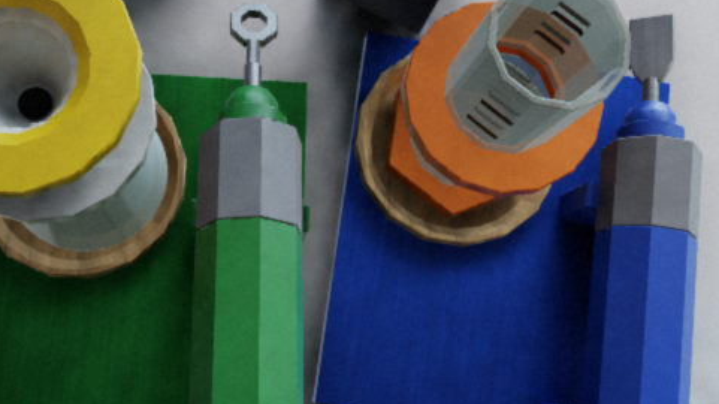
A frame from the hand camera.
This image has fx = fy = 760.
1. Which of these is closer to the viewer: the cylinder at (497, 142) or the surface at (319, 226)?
the cylinder at (497, 142)
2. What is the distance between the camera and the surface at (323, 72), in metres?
approximately 0.195 m
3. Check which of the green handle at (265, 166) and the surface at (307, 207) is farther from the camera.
the surface at (307, 207)
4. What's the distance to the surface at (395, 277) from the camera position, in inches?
approximately 7.1 in
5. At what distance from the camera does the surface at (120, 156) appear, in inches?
approximately 5.2 in
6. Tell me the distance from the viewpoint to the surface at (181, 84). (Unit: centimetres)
approximately 18.2 cm
